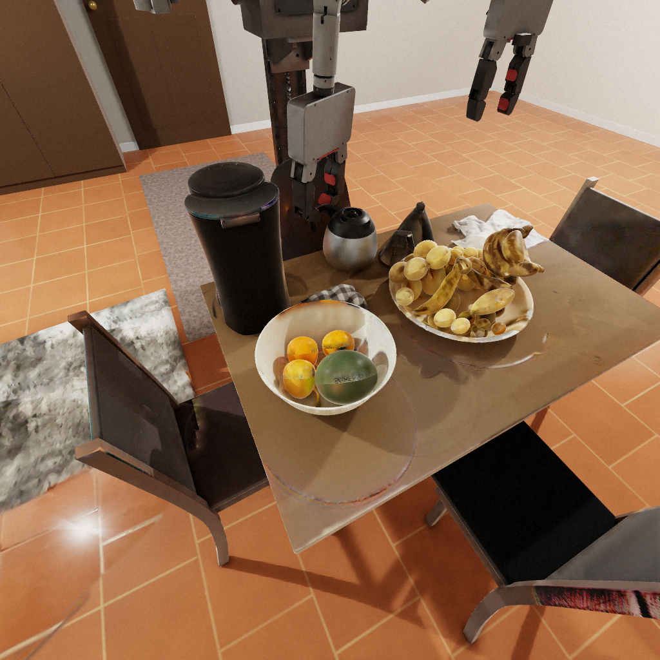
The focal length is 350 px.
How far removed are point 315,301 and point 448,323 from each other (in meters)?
0.27

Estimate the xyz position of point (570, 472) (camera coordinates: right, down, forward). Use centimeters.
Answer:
(56.7, 33.7, 82.8)

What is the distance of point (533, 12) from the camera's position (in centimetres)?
88.5

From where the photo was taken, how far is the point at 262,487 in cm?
87.5

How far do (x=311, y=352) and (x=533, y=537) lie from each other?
613 millimetres

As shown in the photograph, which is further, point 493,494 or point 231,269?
point 493,494

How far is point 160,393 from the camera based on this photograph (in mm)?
851

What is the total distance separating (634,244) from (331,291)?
86.0 cm

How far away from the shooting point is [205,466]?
83.9 centimetres

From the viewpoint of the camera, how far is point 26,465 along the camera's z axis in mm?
1273

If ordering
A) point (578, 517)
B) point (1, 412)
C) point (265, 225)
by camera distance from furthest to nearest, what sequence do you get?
point (1, 412) > point (578, 517) > point (265, 225)

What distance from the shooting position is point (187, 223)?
2410 mm

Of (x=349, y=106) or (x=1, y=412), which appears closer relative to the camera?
(x=349, y=106)

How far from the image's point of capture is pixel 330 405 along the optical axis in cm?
64.2

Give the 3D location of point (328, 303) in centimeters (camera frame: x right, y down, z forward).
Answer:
(-0.3, -5.2, 70.5)

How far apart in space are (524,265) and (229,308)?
1.965ft

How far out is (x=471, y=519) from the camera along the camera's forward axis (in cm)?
76.1
